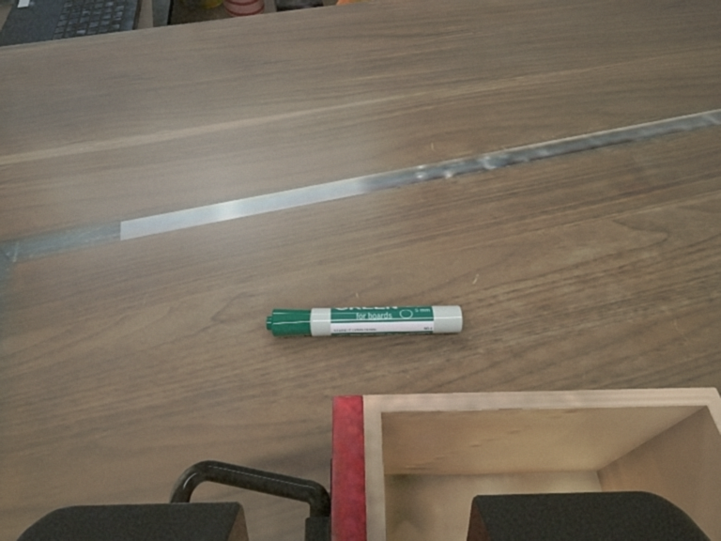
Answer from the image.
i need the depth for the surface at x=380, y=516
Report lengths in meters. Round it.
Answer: ~0.13 m
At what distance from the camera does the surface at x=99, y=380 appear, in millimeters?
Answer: ~290 mm
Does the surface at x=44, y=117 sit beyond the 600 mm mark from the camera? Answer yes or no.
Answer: No
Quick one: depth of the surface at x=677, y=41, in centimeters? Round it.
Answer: ~49 cm
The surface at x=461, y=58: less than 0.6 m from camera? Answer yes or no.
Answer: Yes
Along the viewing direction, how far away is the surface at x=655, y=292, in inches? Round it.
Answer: ~13 in
